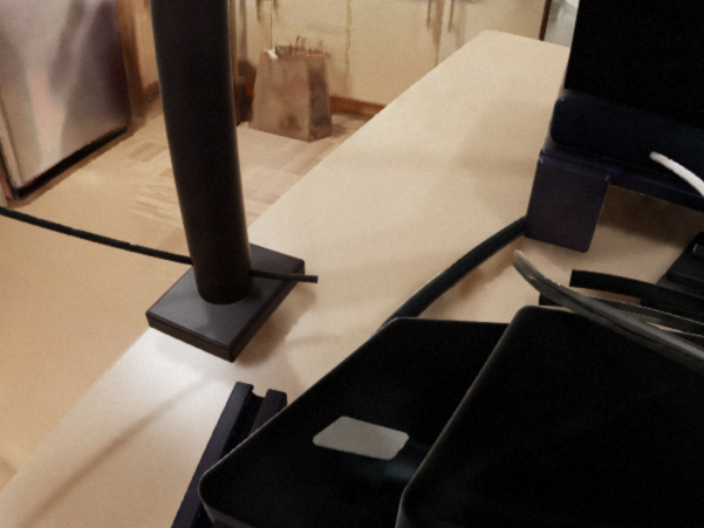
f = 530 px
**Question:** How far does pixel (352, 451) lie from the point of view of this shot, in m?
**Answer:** 0.161 m.

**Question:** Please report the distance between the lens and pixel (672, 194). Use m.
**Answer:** 0.300 m.

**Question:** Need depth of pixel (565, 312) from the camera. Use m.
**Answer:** 0.223 m.

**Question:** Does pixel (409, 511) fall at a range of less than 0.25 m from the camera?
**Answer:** Yes.

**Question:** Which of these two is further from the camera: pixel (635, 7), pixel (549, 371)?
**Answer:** Pixel (635, 7).

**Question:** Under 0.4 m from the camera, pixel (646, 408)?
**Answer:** Yes.

